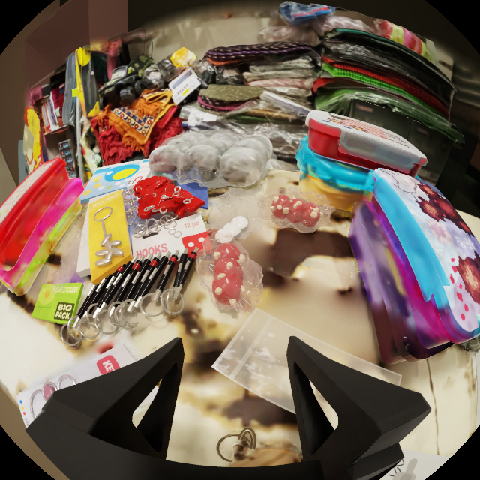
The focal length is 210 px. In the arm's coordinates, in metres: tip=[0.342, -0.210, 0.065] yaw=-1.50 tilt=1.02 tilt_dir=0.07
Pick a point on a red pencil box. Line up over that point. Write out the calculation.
Red pencil box: pixel (40, 187)
Where the gripper would land: (234, 365)
Offset right in the picture ≈ -0.265 m
Offset up in the picture ≈ 0.146 m
Picture right, in the arm's axes = (cos(yaw), sin(yaw)) = (cos(-1.50), sin(-1.50)) = (0.071, -0.997)
Picture up, in the arm's axes = (-sin(yaw), cos(yaw)) = (0.997, 0.071)
Move = offset right · picture right + offset up · picture up = -0.265 · (0.071, -0.997) + 0.146 · (0.997, 0.071) = (0.127, 0.275) m
New position = tip + move = (0.342, -0.210) + (0.127, 0.275) = (0.469, 0.065) m
Length of the move = √(0.127² + 0.275²) = 0.303 m
Lined up before the move (within 0.02 m)? 0.303 ≥ 0.02, so no
